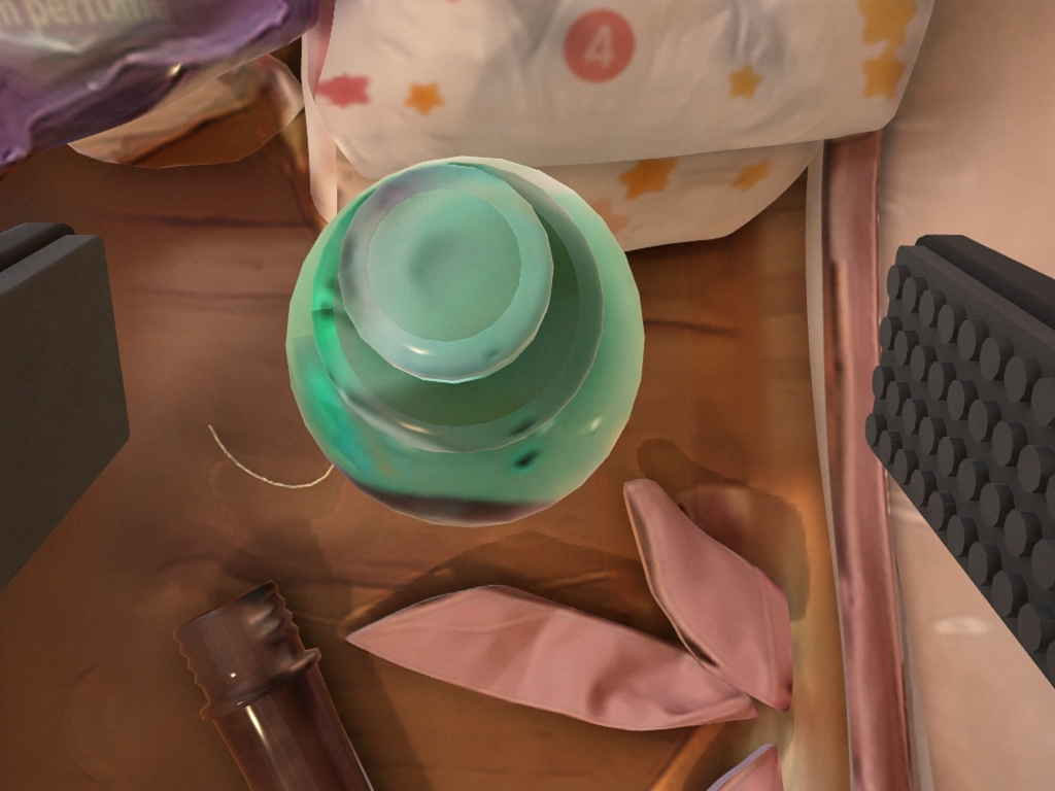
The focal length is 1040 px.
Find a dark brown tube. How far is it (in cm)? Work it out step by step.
Pixel: (265, 651)
Opposite edges: (216, 726), (325, 684)
Apparent size = sqrt((325 - 216)**2 + (726 - 684)**2) = 117 px
Real size ~ 2.7 cm
Depth = focal length * real size / apparent size = 1040 * 2.7 / 117 = 24.0 cm
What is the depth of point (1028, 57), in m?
0.230
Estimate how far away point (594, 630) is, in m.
0.260
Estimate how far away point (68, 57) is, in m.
0.222
